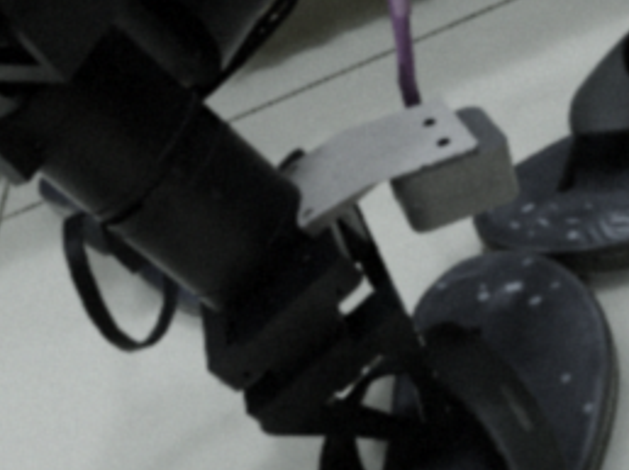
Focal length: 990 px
Estimate the distance between the camera and point (301,325). Report lengths in centimetres. Just the number. -> 34.1
Estimate the distance between the camera and point (608,25). Report lengths in centimetres. Just the number. -> 62.1
Estimate the distance between the camera and point (466,303). Report lengths in centimetres. Just the number. -> 46.7
